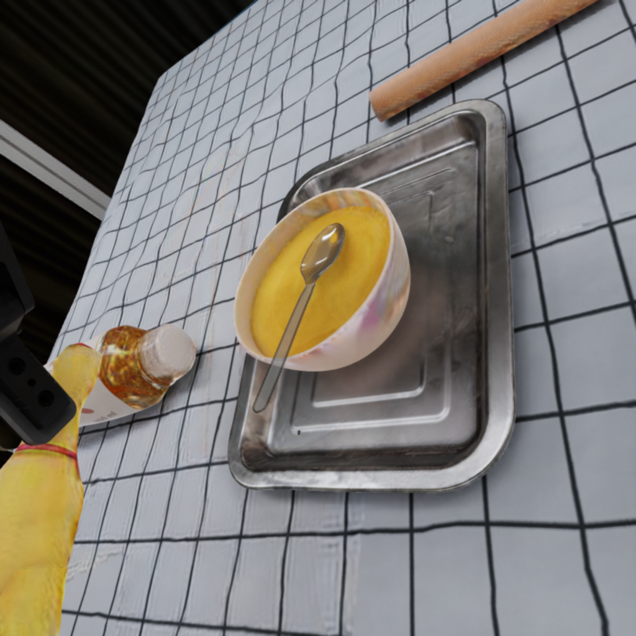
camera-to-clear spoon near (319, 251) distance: 33.1 cm
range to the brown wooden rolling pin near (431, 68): 39.0 cm
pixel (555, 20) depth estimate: 35.1 cm
